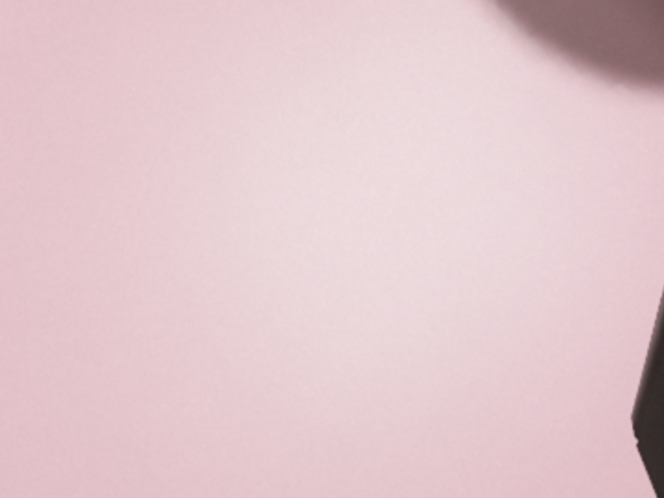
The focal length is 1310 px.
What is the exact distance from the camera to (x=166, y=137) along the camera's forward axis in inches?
8.74

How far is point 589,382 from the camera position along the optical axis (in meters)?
0.223

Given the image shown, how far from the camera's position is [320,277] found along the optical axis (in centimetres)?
21.9

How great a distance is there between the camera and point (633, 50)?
0.251 metres

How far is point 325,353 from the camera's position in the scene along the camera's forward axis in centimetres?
21.4

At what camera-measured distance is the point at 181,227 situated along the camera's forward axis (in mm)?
216

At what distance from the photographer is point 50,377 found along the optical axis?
202mm

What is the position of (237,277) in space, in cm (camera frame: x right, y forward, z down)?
(-1.6, 21.5, 0.5)

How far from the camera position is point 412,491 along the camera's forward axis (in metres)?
0.208

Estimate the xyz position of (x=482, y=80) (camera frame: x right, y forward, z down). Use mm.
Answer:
(28, 241, -31)

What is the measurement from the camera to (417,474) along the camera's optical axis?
21.0 centimetres
